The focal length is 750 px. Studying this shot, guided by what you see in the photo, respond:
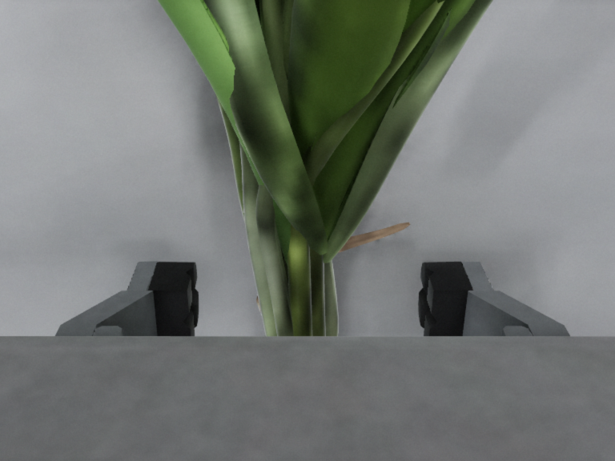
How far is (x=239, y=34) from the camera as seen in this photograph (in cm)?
13.9

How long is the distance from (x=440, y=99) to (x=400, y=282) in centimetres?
5.9

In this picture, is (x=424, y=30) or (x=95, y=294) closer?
(x=424, y=30)

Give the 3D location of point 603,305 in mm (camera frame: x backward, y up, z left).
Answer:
(-239, -24, -94)

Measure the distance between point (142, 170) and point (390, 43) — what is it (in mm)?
109

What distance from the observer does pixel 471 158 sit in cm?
21.6

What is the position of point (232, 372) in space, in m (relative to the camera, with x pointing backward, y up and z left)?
(-0.135, -0.026, 0.013)

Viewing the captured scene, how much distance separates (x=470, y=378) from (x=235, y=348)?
43mm

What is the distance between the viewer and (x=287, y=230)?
0.177 meters

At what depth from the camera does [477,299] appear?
0.578 ft

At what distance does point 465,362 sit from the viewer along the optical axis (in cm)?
13.8

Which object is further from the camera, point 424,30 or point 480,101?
point 480,101

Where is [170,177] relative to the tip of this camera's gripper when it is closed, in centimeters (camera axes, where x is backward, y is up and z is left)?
(-1.7, 2.9, 4.0)

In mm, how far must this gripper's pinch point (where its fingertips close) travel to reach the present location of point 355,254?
34

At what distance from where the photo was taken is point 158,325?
18.2cm

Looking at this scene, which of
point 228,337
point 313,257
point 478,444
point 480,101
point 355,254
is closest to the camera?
point 478,444

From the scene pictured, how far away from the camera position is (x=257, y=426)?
122 millimetres

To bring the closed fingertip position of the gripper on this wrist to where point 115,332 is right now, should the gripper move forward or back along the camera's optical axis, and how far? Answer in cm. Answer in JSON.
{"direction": "back", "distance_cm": 4.0}

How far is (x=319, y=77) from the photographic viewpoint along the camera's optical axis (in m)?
0.136

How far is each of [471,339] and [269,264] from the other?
58 millimetres

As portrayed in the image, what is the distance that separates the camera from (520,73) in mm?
205

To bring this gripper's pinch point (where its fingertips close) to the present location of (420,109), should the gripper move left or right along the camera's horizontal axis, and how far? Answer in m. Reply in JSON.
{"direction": "right", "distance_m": 0.023}

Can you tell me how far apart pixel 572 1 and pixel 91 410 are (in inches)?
6.14

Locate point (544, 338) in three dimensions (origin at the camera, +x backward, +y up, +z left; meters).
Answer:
(-0.146, -0.021, -0.046)

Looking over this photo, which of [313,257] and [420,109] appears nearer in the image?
[420,109]

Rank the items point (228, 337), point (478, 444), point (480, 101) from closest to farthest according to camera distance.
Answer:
1. point (478, 444)
2. point (228, 337)
3. point (480, 101)

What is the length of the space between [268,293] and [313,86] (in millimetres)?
68
